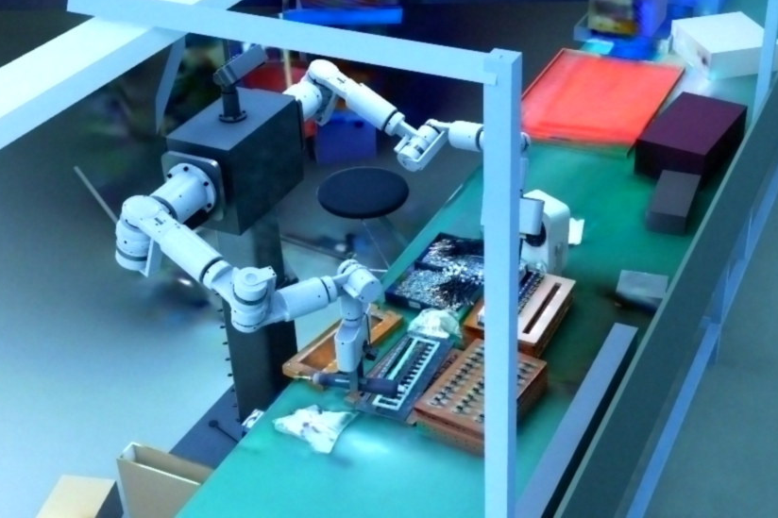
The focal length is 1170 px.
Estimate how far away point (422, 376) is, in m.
2.90
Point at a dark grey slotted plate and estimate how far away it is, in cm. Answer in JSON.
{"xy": [432, 369], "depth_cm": 292.5}
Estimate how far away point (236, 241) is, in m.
2.93
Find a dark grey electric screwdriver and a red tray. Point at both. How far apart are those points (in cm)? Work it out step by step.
Dark grey electric screwdriver: pixel (367, 384), depth: about 276.4 cm
Red tray: pixel (583, 98), depth: about 424.8 cm
Offset across the image: about 108.3 cm
Depth offset = 424.8 - 276.4 = 148.4 cm
Straight-line distance = sqrt(offset across the image^2 + depth offset^2) = sqrt(108.3^2 + 148.4^2) = 183.7 cm
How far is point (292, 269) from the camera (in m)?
4.57
